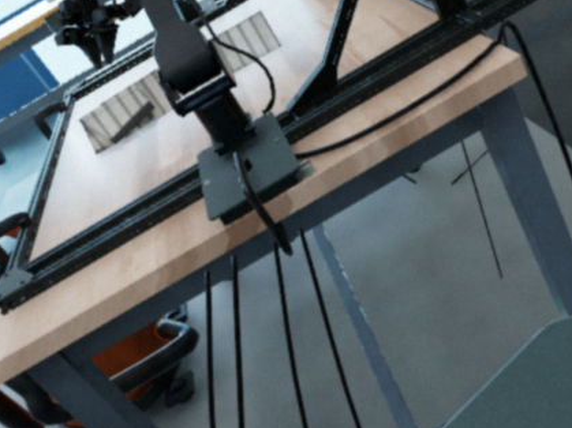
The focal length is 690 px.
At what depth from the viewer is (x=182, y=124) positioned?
4.040 ft

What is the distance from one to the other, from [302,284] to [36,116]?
2.768 feet

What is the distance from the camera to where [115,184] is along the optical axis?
3.806 feet

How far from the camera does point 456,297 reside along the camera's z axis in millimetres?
1650

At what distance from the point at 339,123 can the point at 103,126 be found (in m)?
0.554

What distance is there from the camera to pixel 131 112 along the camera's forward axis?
4.257 ft

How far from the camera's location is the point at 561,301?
1054mm

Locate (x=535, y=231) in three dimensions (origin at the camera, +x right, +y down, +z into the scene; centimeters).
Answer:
(36.1, 2.5, 97.6)

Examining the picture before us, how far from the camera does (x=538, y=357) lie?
19.78 inches

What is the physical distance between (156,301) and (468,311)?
35.44 inches

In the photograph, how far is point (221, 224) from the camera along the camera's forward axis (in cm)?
85.9

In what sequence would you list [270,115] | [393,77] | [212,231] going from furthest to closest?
[270,115], [393,77], [212,231]

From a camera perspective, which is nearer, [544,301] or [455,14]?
[455,14]

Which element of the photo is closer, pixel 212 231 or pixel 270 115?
pixel 212 231

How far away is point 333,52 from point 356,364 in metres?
0.921

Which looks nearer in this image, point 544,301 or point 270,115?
point 270,115

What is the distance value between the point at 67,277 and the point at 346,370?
87.0 centimetres

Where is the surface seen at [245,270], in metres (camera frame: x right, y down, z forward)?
(-0.129, 0.181, 2.241)

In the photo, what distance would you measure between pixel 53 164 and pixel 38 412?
1.988 ft

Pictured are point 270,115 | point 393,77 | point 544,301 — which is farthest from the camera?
point 544,301

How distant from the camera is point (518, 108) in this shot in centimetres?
88.2

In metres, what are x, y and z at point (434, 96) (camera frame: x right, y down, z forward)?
(0.184, -0.146, 0.838)

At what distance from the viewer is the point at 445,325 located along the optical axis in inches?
63.00
